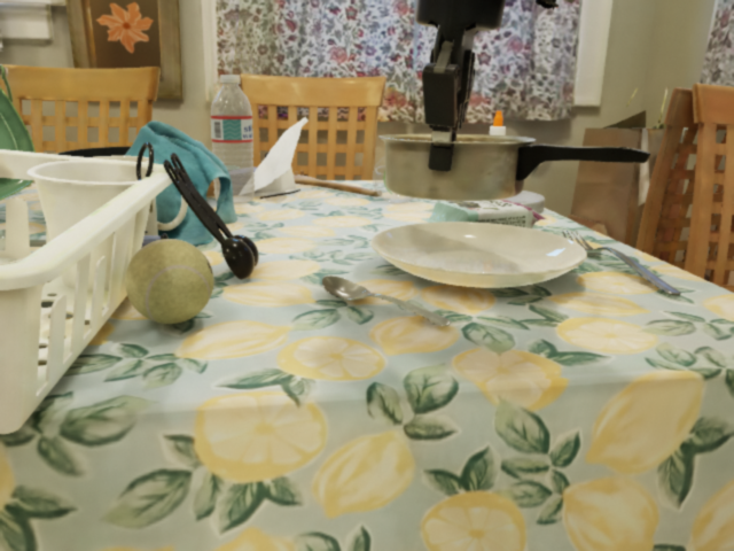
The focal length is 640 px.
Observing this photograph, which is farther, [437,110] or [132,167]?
[132,167]

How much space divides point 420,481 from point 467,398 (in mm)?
67

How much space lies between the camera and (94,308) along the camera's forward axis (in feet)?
1.517

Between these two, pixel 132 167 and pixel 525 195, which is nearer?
pixel 132 167

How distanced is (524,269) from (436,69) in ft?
0.784

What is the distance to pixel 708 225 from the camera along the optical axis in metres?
1.438

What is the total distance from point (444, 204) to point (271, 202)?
33.0cm

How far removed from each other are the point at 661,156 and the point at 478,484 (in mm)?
1342

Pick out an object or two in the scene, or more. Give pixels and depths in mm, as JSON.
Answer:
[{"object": "white plate", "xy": [498, 249], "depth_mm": 730}, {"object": "white paper napkin", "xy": [267, 172], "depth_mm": 1070}, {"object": "silver pot", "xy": [506, 169], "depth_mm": 615}]

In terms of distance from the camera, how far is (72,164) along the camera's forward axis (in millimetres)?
585

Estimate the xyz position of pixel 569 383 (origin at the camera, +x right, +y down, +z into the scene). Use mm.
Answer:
(137, 73, 429)

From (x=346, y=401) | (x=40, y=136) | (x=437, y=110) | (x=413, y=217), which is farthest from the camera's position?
(x=40, y=136)

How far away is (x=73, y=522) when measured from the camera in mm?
393

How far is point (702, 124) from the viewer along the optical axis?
1.419 metres

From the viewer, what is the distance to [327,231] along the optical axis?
0.844 m

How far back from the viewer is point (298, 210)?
3.196 feet

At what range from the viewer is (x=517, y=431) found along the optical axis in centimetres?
43.1

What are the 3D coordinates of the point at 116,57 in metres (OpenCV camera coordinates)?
(-0.763, -0.661, 1.938)
